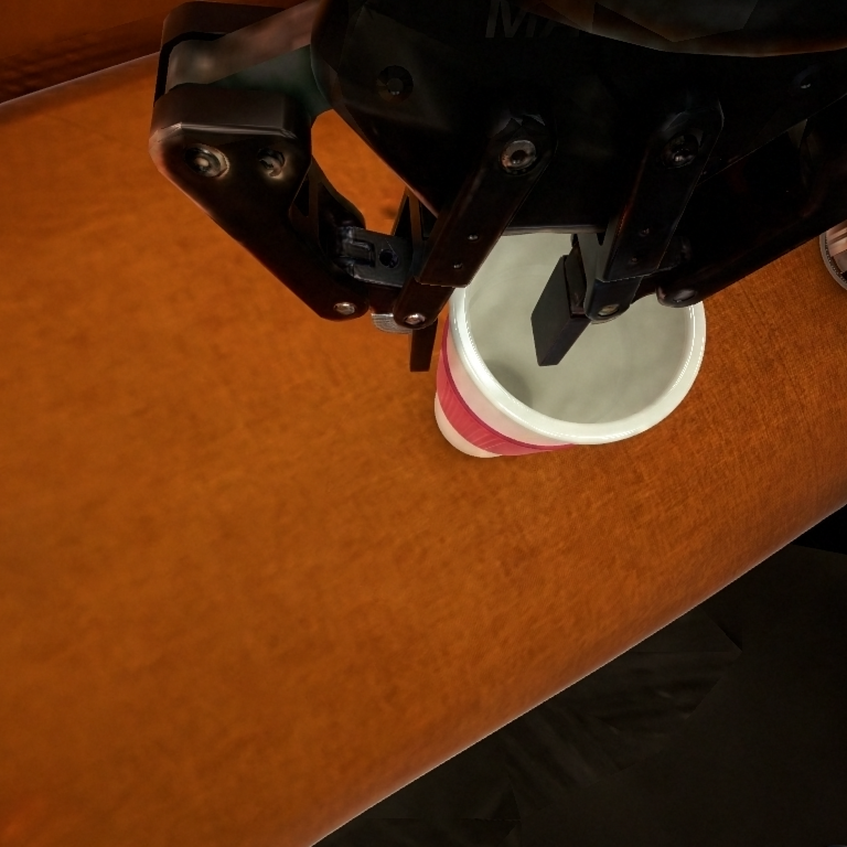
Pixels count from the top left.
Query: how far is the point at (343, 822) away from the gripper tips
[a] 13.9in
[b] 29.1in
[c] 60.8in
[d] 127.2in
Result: a
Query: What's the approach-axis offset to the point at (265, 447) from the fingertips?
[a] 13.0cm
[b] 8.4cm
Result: a
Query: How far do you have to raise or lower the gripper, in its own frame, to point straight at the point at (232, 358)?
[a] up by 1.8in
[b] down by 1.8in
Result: a
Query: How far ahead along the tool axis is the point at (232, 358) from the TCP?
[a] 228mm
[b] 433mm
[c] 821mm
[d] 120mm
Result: d
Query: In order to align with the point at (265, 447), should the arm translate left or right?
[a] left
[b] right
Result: a
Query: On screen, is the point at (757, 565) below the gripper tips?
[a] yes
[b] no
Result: a
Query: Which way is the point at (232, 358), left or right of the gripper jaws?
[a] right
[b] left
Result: b
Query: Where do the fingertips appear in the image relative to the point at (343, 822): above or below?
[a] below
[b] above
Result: b
